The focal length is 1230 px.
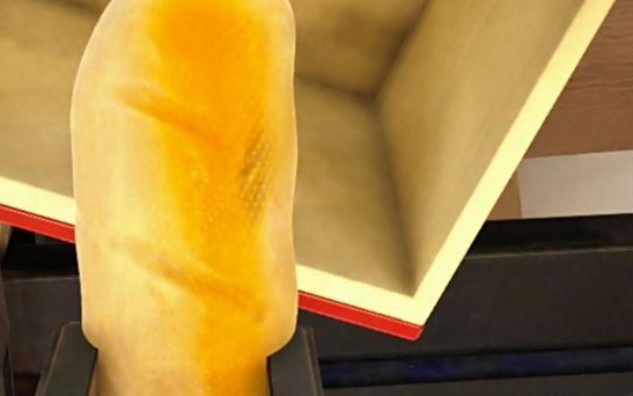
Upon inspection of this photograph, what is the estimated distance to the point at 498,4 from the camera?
262 millimetres

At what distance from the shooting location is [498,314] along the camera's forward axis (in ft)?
1.247

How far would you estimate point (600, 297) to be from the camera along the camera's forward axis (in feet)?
1.242

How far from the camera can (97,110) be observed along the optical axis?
0.174m

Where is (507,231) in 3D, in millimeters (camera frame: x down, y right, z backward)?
(10, 57, -376)

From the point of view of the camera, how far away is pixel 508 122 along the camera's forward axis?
0.788 feet

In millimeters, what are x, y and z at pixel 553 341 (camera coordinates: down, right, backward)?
(43, 72, -388)

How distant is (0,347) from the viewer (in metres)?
0.334

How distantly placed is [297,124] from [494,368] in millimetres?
124

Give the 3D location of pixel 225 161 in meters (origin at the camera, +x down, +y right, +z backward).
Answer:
(-0.005, -0.013, -0.173)

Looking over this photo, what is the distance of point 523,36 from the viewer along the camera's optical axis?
0.803 feet

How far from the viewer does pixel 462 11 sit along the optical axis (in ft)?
0.925

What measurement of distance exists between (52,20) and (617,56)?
15.3cm

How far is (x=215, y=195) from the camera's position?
17.2cm
